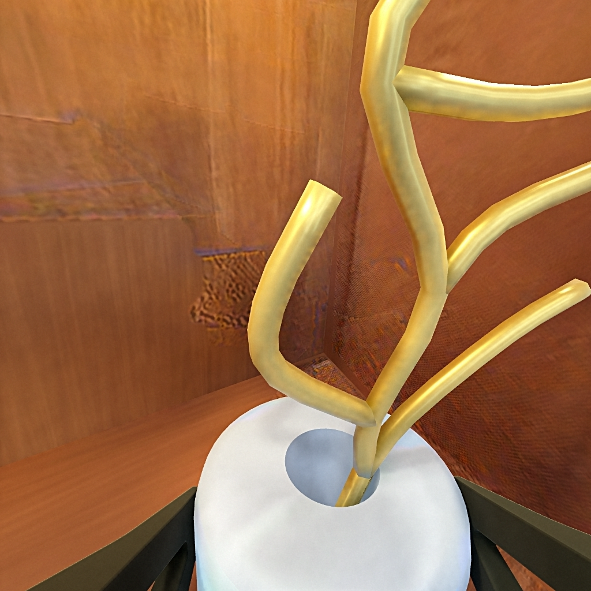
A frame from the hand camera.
By my estimate, the decorative branch at pixel (386, 88) is 49 mm from the camera.
Measured from the camera, the spot at (307, 403) is 73 mm away.
Taking depth into account, the decorative branch at pixel (386, 88) and the spot at (80, 535) are 237 mm apart.
